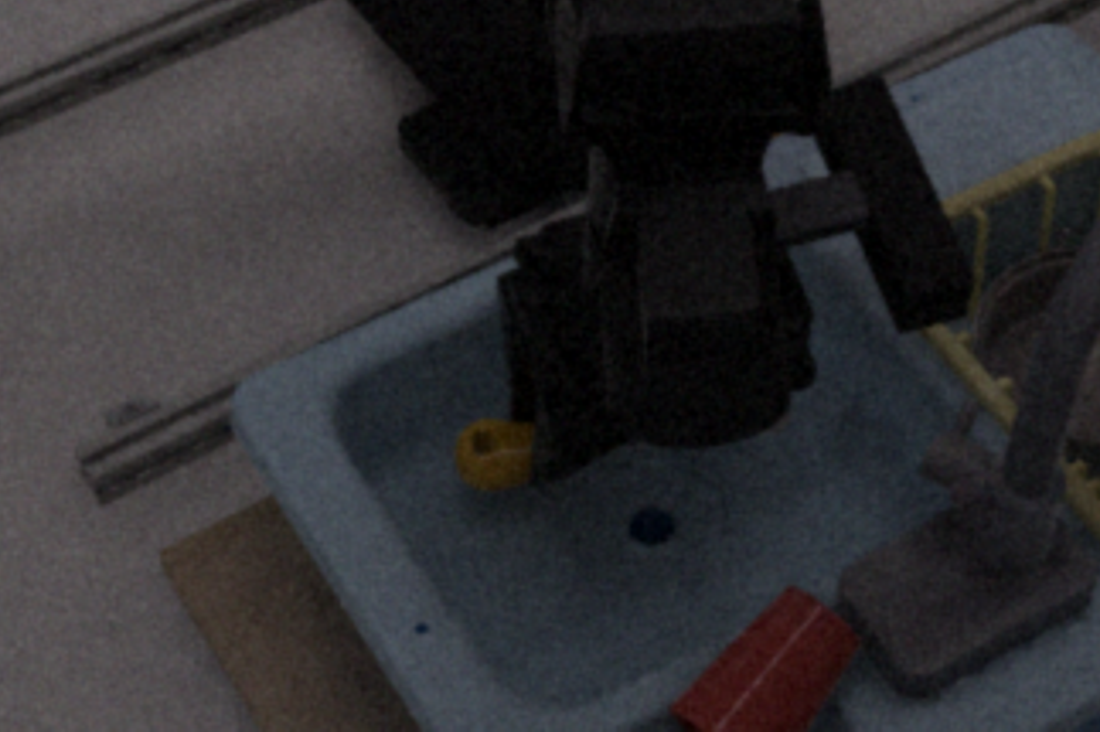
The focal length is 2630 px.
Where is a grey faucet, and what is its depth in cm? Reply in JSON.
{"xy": [941, 587], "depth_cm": 90.0}
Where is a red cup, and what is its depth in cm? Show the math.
Pixel: (791, 651)
Opposite edges: (732, 643), (810, 721)
Size in pixels = √((810 - 732)² + (721 - 643)²) = 110 px
Actual size ≈ 3.6 cm
Distance from the camera = focal length · actual size / size in pixels = 2630 · 3.6 / 110 = 86.1 cm
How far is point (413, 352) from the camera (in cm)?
100.1
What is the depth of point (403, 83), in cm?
123.4
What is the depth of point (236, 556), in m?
1.035
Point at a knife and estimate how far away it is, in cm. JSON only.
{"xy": [498, 440], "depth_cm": 99.9}
